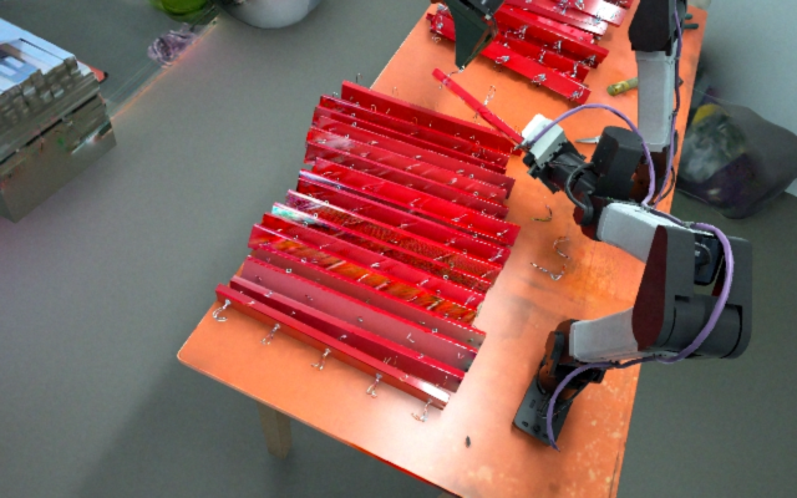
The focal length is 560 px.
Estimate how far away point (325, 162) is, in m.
1.055
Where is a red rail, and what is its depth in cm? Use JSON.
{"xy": [374, 153], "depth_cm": 109.2}
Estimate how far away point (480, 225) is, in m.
1.051
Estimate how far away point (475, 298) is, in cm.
94.0
